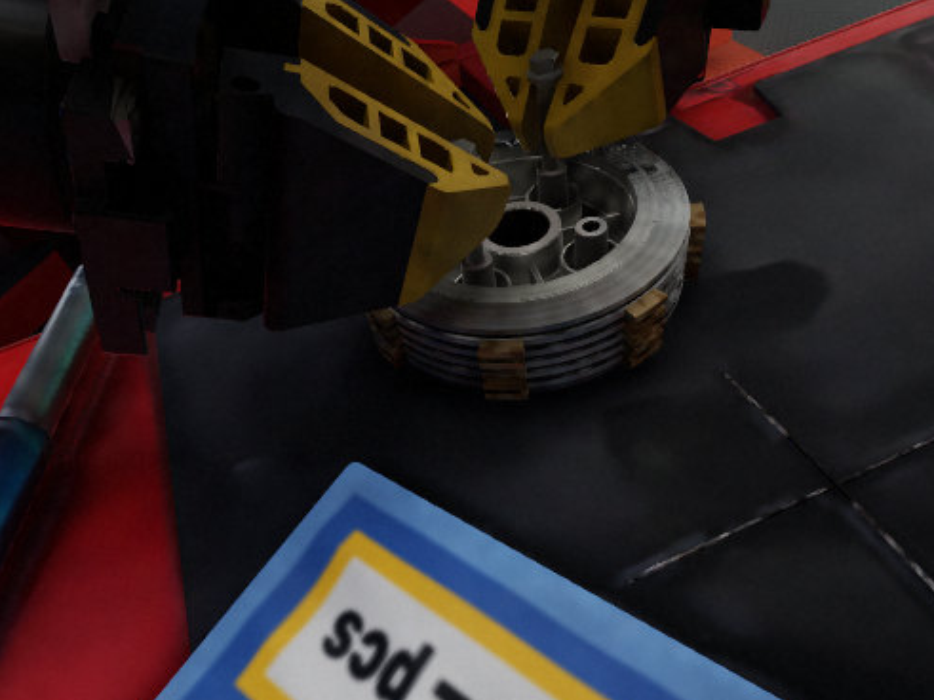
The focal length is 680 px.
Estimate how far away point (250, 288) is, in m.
0.177
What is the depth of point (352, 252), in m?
0.160
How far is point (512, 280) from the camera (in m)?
0.226
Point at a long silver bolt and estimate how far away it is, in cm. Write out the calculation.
Position in the image: (544, 84)
Edges: (544, 49), (544, 171)
Span in pixels = 171 − 49 = 122 px
Actual span ≈ 3.8 cm
Distance = focal length × actual span / span in pixels = 680 × 3.8 / 122 = 21.2 cm
